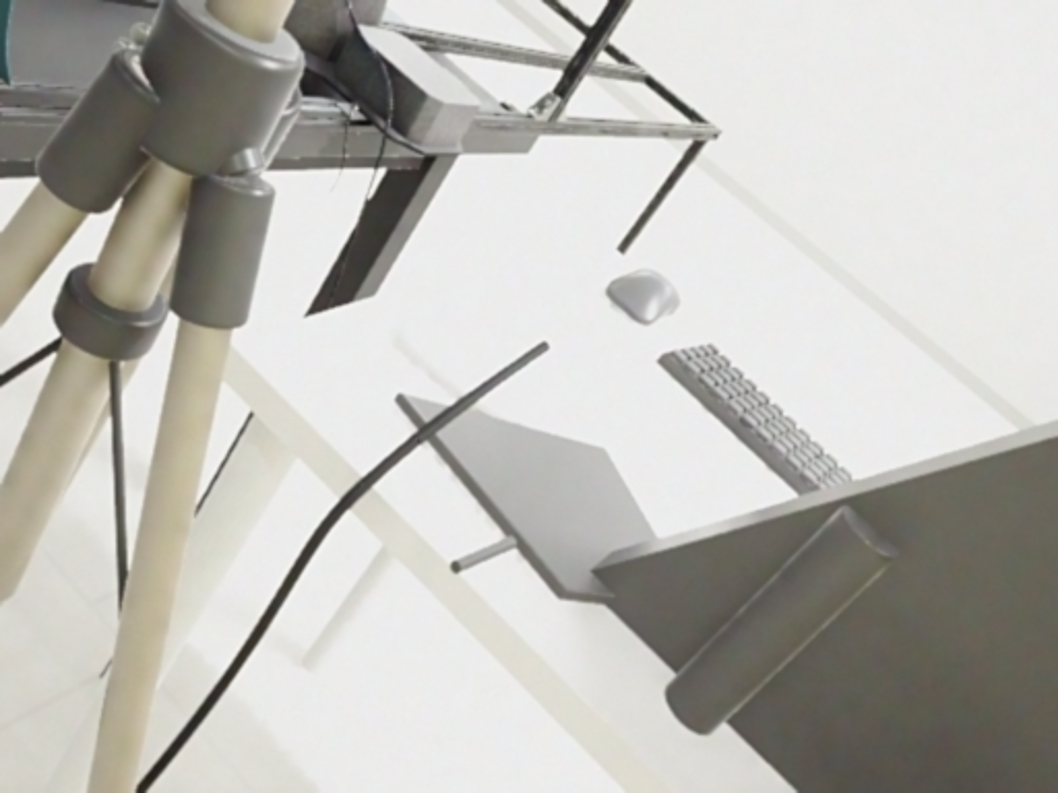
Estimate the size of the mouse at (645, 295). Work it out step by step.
Real size: about 6.0 cm
Opposite edges: (624, 274), (667, 317)
Size in pixels = sqrt((667 - 624)^2 + (317 - 274)^2) = 61 px
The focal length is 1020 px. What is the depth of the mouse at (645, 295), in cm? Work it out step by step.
Depth = focal length * real size / size in pixels = 1020 * 6.0 / 61 = 100.3 cm
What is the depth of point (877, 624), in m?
0.53
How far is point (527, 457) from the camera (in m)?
0.67
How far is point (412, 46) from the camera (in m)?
0.93
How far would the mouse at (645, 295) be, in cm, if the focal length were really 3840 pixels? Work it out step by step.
Depth = focal length * real size / size in pixels = 3840 * 6.0 / 61 = 377.7 cm
